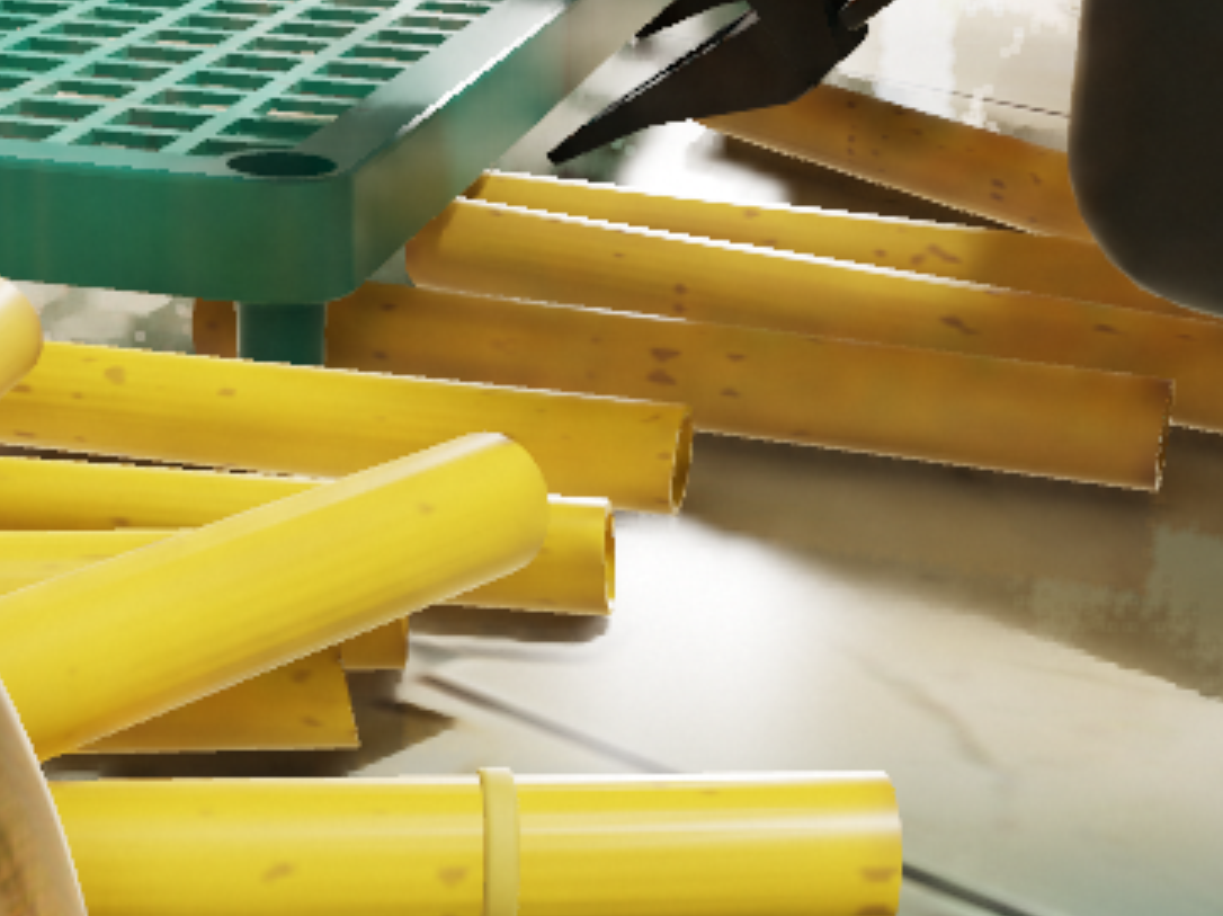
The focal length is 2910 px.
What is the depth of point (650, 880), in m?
0.330
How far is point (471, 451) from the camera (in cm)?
38.1
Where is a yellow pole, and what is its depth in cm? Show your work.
Pixel: (146, 603)
Edge pixels: (239, 514), (297, 658)
Span in the image = sqrt((297 - 239)^2 + (658 - 514)^2) = 155 px
Actual span: about 1.9 cm
Distance = focal length * actual span / span in the image = 2910 * 1.9 / 155 = 35.7 cm
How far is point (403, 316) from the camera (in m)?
0.530
